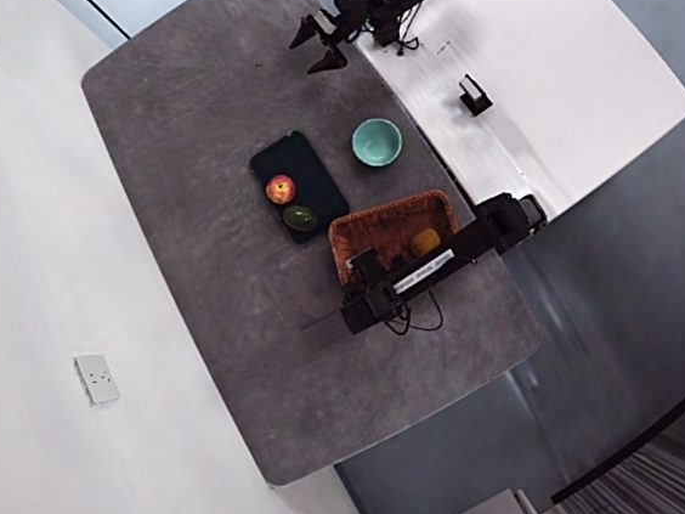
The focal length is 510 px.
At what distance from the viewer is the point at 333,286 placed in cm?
123.8

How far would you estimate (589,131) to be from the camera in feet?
3.880

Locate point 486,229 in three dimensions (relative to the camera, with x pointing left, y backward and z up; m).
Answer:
(-0.227, -0.776, 0.042)

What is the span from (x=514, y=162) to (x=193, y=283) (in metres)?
0.880

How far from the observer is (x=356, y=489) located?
1879mm

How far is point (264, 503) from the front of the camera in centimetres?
111.4

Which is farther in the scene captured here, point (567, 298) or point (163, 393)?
point (567, 298)

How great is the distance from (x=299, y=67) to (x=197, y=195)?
1.481 ft

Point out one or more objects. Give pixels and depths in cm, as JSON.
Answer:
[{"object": "teal bowl", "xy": [381, 145], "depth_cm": 126.2}]

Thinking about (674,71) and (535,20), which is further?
(674,71)

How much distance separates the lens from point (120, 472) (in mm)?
699

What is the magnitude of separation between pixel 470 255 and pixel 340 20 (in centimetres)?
67.4

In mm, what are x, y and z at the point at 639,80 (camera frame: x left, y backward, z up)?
(-826, -1168, 455)

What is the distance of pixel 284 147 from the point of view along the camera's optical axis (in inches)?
50.97

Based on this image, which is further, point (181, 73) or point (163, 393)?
point (181, 73)

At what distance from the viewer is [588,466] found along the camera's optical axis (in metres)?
1.771

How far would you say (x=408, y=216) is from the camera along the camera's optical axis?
4.012 ft

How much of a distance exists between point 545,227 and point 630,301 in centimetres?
47.3
